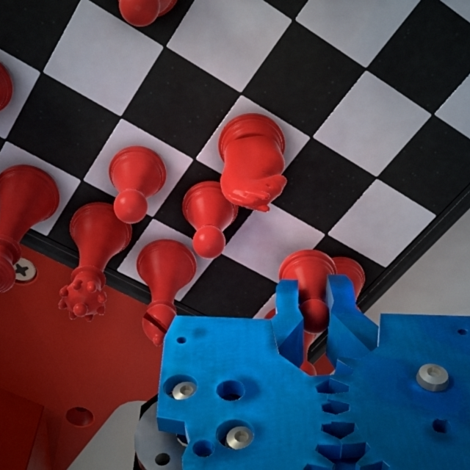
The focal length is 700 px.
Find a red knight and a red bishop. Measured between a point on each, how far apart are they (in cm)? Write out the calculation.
Red knight: at (262, 139), depth ≈ 17.0 cm
Red bishop: at (160, 258), depth ≈ 19.2 cm
Gap across the image ≈ 4.0 cm
Depth gap = 19.2 - 17.0 = 2.2 cm
Total distance = √(gap across the image² + depth gap²) = √(4.0² + 2.2²) = 4.6 cm
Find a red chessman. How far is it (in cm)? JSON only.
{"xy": [87, 226], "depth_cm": 18.4}
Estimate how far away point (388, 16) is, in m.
0.161
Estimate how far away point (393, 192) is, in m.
0.188
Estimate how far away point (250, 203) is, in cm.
15.4
